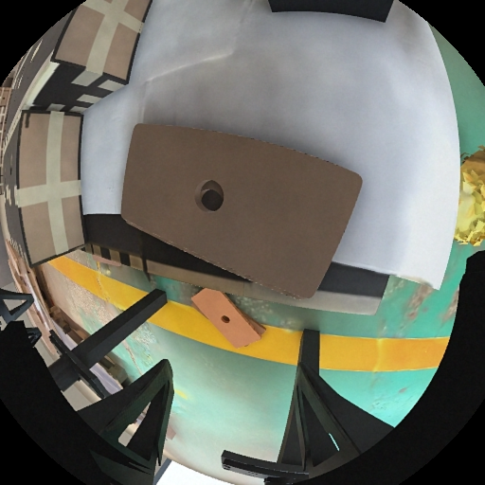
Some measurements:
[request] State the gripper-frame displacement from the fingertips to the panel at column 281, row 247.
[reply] 34 millimeters to the right, 50 millimeters up and 67 millimeters forward.
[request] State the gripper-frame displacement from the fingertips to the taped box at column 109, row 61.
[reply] 144 millimeters to the left, 255 millimeters up and 104 millimeters forward.
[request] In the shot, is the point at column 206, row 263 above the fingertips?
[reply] Yes.
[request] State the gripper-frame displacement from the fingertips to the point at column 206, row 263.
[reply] 29 millimeters to the left, 20 millimeters up and 110 millimeters forward.
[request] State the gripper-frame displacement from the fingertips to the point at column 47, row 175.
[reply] 263 millimeters to the left, 134 millimeters up and 120 millimeters forward.
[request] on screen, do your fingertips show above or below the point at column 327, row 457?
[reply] Above.
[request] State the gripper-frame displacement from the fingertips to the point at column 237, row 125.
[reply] 2 millimeters to the right, 145 millimeters up and 97 millimeters forward.
